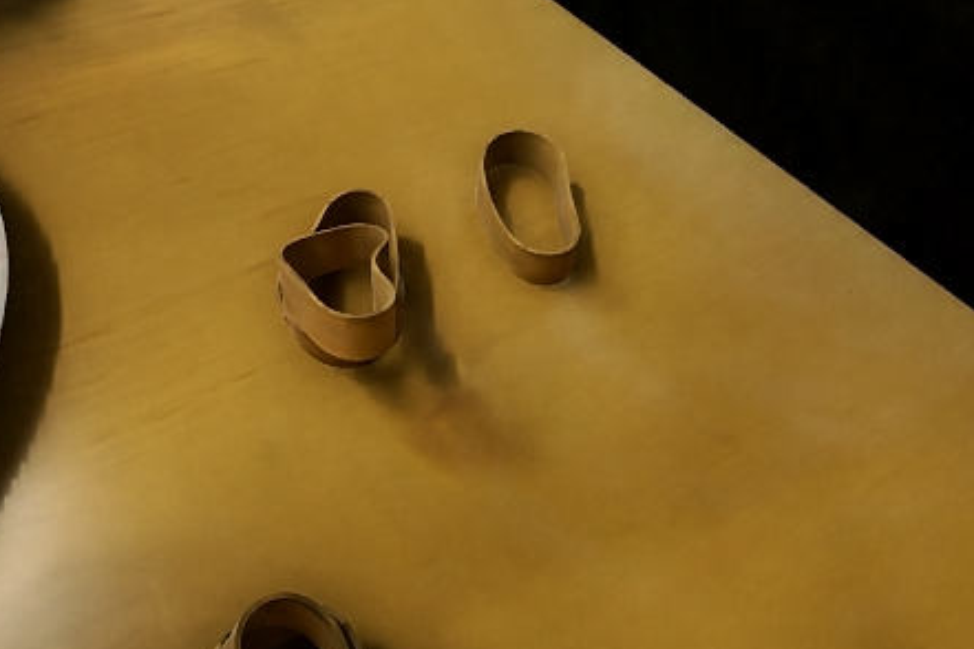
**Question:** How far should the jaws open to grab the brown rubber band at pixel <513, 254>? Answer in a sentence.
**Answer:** For the brown rubber band at pixel <513, 254>, the width is 26mm.

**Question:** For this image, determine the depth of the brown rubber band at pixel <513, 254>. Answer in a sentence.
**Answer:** Relative to the camera, the brown rubber band at pixel <513, 254> sits at a depth of 168mm.

